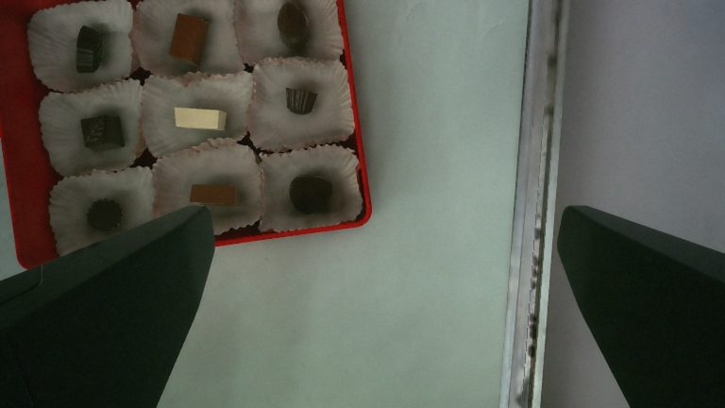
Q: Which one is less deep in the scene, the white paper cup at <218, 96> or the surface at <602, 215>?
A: the surface at <602, 215>
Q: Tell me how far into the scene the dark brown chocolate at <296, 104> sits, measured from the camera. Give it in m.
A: approximately 0.367 meters
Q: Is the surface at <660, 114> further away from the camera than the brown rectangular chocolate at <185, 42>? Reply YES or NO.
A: NO
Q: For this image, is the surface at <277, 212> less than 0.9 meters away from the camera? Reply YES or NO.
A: YES
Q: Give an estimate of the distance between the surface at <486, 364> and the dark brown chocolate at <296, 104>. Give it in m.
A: approximately 0.260 meters
